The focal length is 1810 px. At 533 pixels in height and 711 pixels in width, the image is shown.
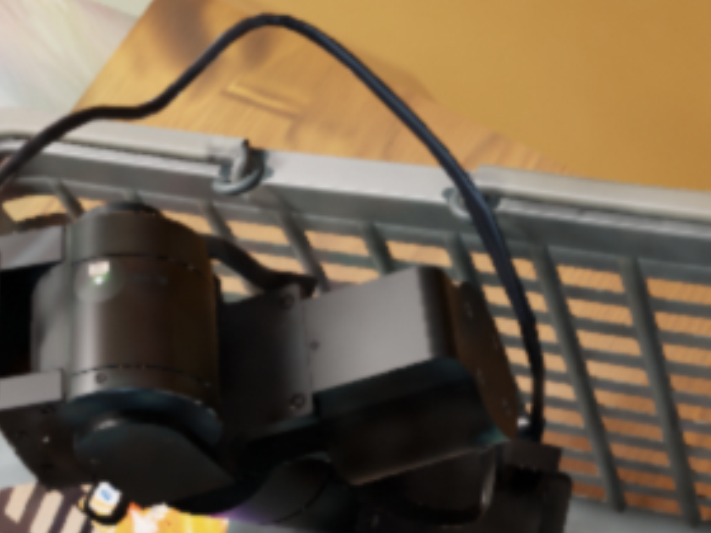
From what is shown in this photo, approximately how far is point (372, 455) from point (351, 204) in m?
0.133

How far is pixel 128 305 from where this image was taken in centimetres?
56.2

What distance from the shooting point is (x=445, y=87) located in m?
1.040

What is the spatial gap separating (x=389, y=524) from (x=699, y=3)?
276 millimetres

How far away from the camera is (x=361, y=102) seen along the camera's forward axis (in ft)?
3.551

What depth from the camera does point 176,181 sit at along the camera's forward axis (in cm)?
73.9

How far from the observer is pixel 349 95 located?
108.8 cm

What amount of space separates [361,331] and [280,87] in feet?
1.748

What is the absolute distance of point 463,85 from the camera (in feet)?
3.351

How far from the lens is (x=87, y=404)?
0.550 m

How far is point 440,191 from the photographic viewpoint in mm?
689

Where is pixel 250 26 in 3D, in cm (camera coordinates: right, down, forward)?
(-3.6, -8.2, 62.2)

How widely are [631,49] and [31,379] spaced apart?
1.357ft

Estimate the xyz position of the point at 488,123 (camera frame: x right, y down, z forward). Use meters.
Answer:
(0.077, -0.082, 1.039)

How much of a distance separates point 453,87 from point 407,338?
46.7 cm

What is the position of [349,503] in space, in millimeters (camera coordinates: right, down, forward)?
(-2, 90, 687)

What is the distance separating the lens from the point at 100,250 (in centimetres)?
57.5

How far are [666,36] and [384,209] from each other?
0.677ft
